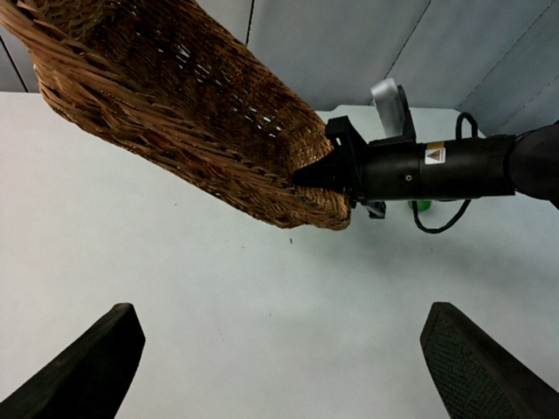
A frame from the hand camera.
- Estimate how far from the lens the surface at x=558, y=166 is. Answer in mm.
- Estimated at 197 mm.
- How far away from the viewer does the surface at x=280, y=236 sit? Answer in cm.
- The surface at x=280, y=236 sits about 44.6 cm away.
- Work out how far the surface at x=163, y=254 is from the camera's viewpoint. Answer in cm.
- Its depth is about 37.8 cm.
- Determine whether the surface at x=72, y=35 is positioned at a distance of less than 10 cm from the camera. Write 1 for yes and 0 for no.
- 0
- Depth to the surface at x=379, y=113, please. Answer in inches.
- Roughly 12.0 in from the viewpoint.
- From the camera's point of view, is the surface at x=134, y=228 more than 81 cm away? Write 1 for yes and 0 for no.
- 0
